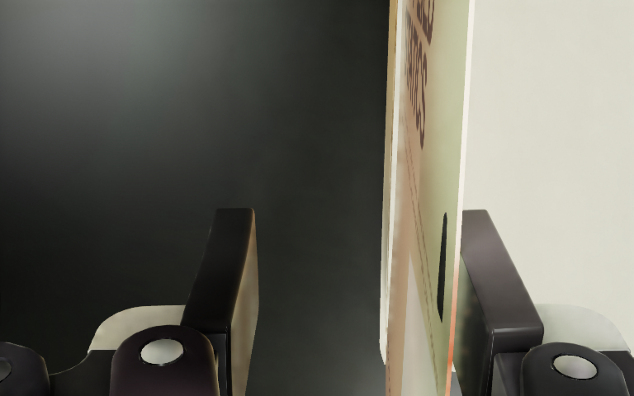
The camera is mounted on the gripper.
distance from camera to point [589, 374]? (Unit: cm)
8.7
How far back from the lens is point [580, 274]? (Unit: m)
0.309
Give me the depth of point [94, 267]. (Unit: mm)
399
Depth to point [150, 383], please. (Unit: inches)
3.2
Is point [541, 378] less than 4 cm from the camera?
No.
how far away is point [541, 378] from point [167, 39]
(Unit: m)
0.290
